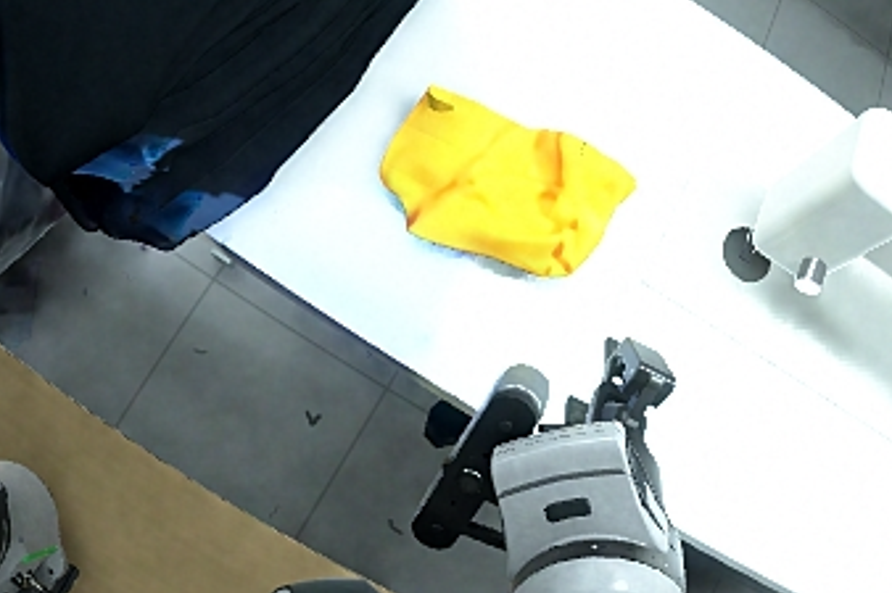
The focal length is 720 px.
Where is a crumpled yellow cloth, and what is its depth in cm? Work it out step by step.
Position in the image: (489, 164)
Opposite edges: (388, 148), (606, 225)
Size in the image = sqrt((606 - 388)**2 + (225 - 148)**2) = 231 px
True size ~ 21.1 cm
Distance = focal length * true size / size in the image = 720 * 21.1 / 231 = 65.8 cm
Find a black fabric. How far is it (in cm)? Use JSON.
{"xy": [149, 230], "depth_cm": 55.7}
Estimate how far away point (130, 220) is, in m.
0.542
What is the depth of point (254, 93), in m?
0.527
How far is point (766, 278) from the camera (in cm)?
69.0
